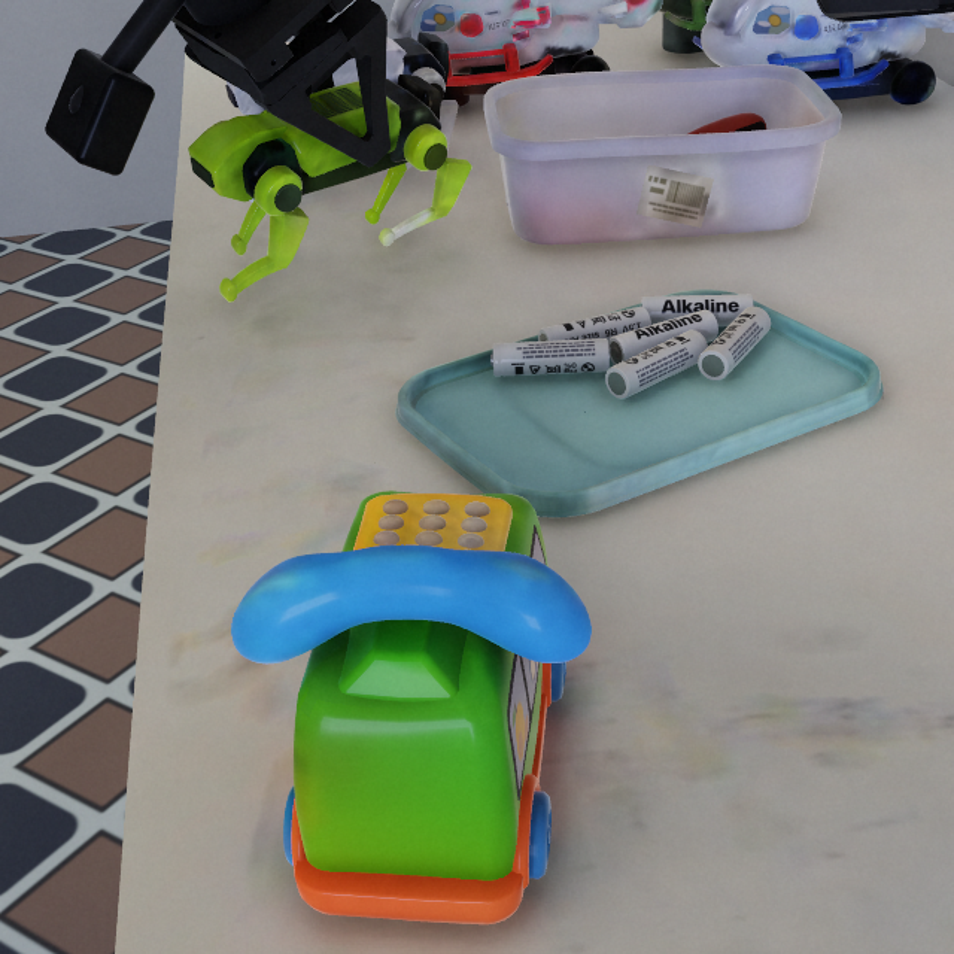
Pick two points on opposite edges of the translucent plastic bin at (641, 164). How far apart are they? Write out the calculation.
Real size ~ 16.3 cm
Opposite edges: (501, 162), (825, 144)
Size in the image = sqrt((825 - 501)**2 + (162 - 144)**2) = 324 px
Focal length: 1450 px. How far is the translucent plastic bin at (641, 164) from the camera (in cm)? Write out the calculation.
Depth = focal length * real size / size in the image = 1450 * 16.3 / 324 = 72.9 cm
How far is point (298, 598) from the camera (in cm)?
33.4
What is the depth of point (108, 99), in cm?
60.8
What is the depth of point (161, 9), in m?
0.617
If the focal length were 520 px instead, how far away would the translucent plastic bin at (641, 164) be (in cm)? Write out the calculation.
Depth = focal length * real size / size in the image = 520 * 16.3 / 324 = 26.2 cm
